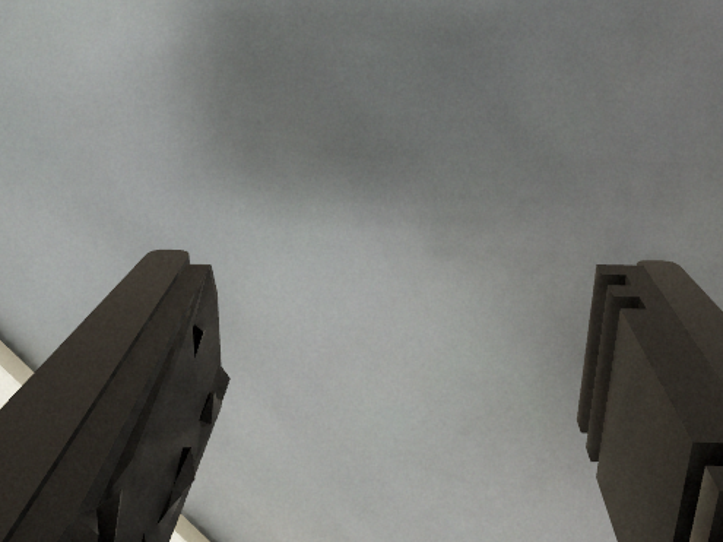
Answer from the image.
Question: Tell me the distance between the point at (129, 35) and the point at (663, 119). Report lengths in centimeters. Digits only.
Answer: 10

Question: Tell me the distance between the point at (184, 276) and the point at (209, 139). Report lengths in centimeters. Digits only.
Answer: 9

Question: Tell me the distance between the point at (433, 313) and the point at (251, 35). Report lengths in centimeters. Digits only.
Answer: 7

